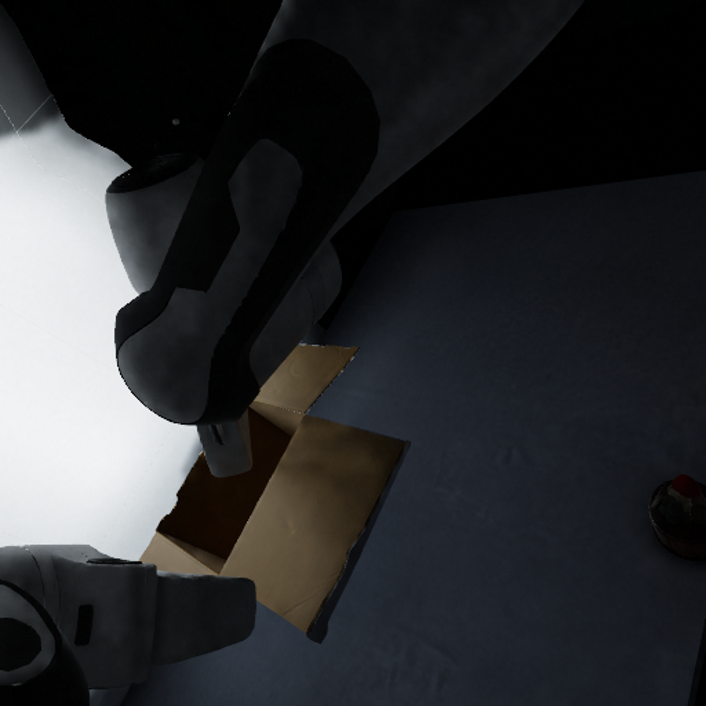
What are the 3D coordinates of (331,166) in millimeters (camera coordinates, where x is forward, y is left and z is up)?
(211, 8, 73)

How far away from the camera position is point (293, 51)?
200 mm

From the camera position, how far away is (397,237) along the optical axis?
3.147 ft

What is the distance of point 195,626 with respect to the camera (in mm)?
327

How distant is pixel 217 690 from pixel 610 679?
0.45 m

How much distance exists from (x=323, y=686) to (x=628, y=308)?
537mm

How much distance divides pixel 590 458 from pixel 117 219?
485 millimetres

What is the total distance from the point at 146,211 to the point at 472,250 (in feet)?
1.85

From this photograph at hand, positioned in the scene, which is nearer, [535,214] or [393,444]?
[393,444]

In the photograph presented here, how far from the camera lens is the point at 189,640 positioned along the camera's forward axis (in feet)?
1.06

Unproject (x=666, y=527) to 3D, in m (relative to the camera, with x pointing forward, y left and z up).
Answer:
(0.433, -0.253, -0.141)

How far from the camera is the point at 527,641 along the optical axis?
1.596 feet

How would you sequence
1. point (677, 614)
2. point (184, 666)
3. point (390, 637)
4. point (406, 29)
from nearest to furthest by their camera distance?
point (406, 29), point (677, 614), point (390, 637), point (184, 666)

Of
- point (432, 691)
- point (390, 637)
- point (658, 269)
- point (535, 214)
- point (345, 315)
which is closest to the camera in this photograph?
point (432, 691)

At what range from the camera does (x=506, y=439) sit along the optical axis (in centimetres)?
61.2

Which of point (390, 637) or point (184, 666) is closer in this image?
point (390, 637)

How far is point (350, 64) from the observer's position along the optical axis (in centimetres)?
20.0

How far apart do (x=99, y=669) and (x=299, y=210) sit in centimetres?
27.2

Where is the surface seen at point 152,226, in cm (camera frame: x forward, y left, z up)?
(37.7, 14.1, 8.9)

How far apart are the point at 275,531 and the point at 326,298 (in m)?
0.24

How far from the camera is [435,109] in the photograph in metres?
0.21

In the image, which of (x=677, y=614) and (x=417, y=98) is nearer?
(x=417, y=98)

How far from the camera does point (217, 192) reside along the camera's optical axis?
23.6 cm
